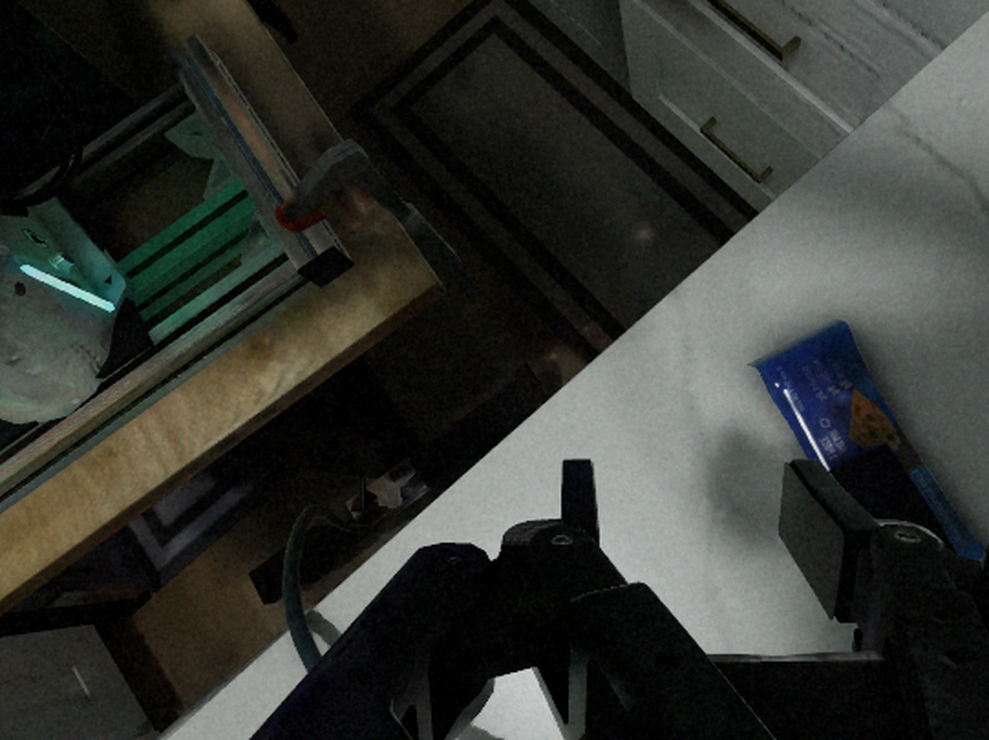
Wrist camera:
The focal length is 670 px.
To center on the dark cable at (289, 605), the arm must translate left.
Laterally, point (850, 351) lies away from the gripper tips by eleven centimetres to the right.
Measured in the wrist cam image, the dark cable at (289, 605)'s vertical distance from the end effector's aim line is thirteen centimetres down.
